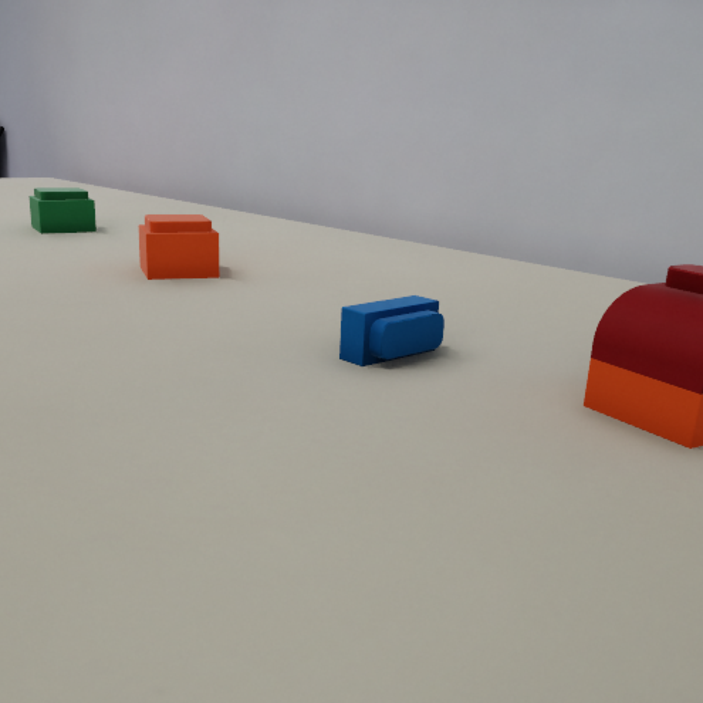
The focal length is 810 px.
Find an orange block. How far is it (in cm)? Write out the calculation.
Location: (182, 235)
Opposite edges: (139, 247), (218, 245)
Size in pixels = sqrt((218 - 139)^2 + (247 - 245)^2) = 79 px
Real size ≈ 3.6 cm
Distance = focal length * real size / size in pixels = 810 * 3.6 / 79 = 36.9 cm
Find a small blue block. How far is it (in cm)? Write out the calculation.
Location: (404, 338)
Opposite edges: (341, 338), (444, 321)
Size in pixels = sqrt((444 - 341)^2 + (338 - 321)^2) = 104 px
Real size ≈ 3.2 cm
Distance = focal length * real size / size in pixels = 810 * 3.2 / 104 = 24.9 cm
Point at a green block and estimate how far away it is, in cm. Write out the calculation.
Location: (56, 206)
Opposite edges: (29, 211), (94, 209)
Size in pixels = sqrt((94 - 29)^2 + (211 - 209)^2) = 65 px
Real size ≈ 3.9 cm
Distance = focal length * real size / size in pixels = 810 * 3.9 / 65 = 48.6 cm
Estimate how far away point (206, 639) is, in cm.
10.6
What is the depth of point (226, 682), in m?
0.099
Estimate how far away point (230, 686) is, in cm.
9.8
